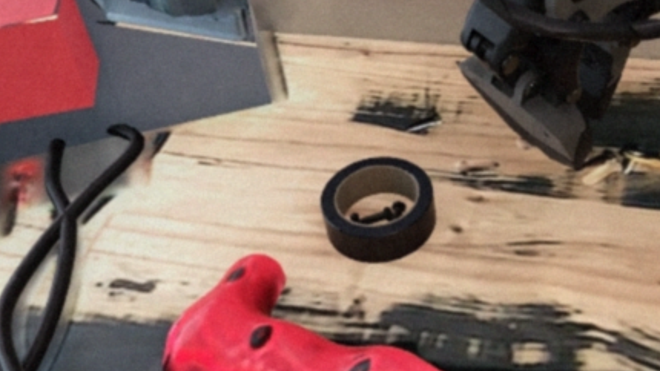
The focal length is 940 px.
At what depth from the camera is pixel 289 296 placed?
1.284 ft

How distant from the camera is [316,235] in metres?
0.41

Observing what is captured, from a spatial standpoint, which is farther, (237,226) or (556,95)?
(237,226)

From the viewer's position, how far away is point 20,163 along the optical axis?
18.90 inches

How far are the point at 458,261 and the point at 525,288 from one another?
0.03 m

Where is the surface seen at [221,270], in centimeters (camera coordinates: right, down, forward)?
(-4.4, 3.6, 40.8)

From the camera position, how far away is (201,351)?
14.26 inches

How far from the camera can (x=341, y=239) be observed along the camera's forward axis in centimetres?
39.3

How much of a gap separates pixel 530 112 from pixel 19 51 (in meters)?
0.21

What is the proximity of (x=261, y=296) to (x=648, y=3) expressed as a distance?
0.618 feet

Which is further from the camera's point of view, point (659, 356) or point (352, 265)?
point (352, 265)

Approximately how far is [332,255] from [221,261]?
47 mm

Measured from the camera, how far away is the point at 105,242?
43.1cm

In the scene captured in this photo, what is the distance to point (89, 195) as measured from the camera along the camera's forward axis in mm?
447

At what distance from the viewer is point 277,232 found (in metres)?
0.42

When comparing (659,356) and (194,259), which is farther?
(194,259)

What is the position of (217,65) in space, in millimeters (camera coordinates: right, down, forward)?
(-53, -58, 463)
